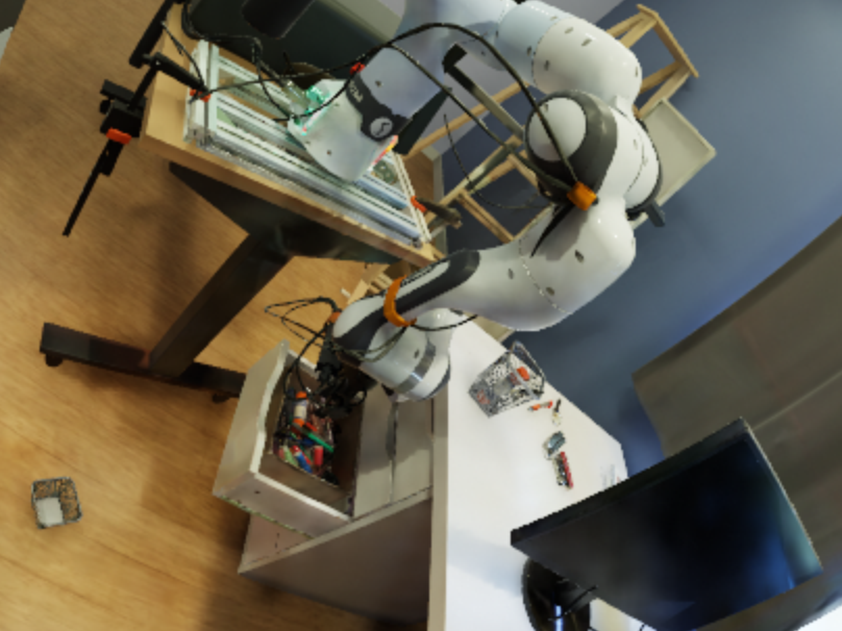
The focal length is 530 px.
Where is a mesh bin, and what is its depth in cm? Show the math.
Position in the image: (474, 390)
Edges: (491, 364), (523, 403)
Apparent size = sqrt((523 - 491)^2 + (403 - 364)^2) = 50 px
True size ≈ 9.0 cm
Depth = focal length * true size / apparent size = 530 * 9.0 / 50 = 95.4 cm
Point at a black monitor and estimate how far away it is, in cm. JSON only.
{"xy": [636, 532], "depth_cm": 56.5}
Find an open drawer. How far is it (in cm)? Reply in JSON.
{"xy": [244, 463], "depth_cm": 87.5}
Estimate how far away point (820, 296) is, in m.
1.00
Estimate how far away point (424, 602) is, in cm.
121.2
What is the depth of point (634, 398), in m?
1.45
